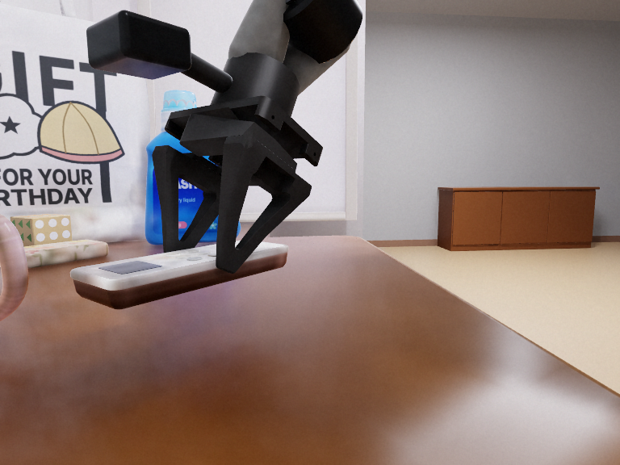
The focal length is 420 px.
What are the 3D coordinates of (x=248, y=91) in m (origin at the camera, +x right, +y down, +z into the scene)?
(-0.041, -0.093, 0.280)

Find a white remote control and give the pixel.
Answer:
(134,287)

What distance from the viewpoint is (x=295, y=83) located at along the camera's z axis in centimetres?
30.2

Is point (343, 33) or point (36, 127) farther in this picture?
point (36, 127)

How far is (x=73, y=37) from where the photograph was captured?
0.653 meters

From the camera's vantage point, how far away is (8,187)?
61.3 cm

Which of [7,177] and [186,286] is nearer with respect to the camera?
[186,286]

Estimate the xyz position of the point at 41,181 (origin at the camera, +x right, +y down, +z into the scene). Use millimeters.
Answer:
(-404, -77, 639)

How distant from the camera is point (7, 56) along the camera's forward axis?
607 millimetres

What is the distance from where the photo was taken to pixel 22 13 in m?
0.612

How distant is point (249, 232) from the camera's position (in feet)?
0.897

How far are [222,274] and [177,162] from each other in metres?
0.090

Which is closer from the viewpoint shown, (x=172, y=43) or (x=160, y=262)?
(x=172, y=43)

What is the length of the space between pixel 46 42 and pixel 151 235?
324 mm

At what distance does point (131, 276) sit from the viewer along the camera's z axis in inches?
8.67

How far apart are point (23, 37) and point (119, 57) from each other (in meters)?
0.544

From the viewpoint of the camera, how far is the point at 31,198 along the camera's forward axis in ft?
2.069

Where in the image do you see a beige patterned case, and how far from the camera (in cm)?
[94, 247], 56.4 cm

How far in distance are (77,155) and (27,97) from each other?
0.102 m
